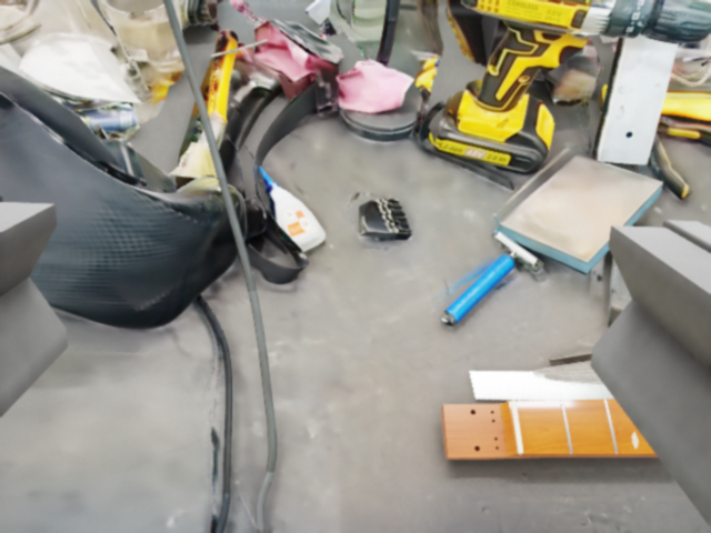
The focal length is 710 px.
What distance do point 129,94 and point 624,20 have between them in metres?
0.46

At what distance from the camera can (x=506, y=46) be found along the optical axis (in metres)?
0.60

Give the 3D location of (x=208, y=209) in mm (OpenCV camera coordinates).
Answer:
(-113, -44, 544)

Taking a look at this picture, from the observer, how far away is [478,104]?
666 millimetres

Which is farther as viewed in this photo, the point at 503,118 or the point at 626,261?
the point at 503,118

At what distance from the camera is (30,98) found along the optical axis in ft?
1.81

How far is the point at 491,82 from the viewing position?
2.091 ft

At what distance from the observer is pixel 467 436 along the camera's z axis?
53.8 centimetres

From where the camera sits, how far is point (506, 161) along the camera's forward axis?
684 millimetres

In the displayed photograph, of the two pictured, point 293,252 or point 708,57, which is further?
point 708,57

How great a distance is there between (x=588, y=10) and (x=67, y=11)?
1.631 feet

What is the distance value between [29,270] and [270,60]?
2.109 feet

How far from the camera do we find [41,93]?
21.91 inches

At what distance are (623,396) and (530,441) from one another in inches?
18.38

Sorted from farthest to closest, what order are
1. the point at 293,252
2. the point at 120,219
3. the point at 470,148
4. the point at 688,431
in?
the point at 470,148 > the point at 293,252 > the point at 120,219 > the point at 688,431

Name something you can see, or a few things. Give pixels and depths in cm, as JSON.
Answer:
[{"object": "sanding block", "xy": [580, 208], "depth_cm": 63.9}, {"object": "metal ruler", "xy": [629, 96], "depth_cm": 65.9}, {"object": "yellow cordless drill", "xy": [488, 136], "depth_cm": 67.5}, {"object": "white wrapping", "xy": [81, 79], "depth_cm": 69.7}]

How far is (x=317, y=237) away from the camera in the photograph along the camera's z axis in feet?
2.06

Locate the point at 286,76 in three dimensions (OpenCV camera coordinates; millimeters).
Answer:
(-69, -189, 703)
